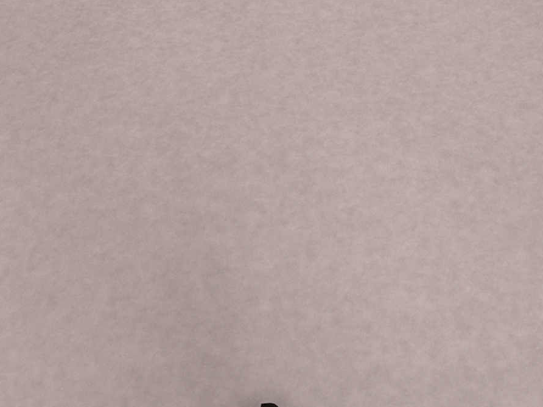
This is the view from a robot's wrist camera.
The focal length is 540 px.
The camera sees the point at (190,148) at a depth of 15.0 centimeters.
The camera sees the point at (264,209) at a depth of 14.1 centimeters.
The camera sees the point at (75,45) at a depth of 17.3 centimeters.
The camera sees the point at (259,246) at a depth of 13.6 centimeters.
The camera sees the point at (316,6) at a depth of 18.0 centimeters.
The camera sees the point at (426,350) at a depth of 12.3 centimeters.
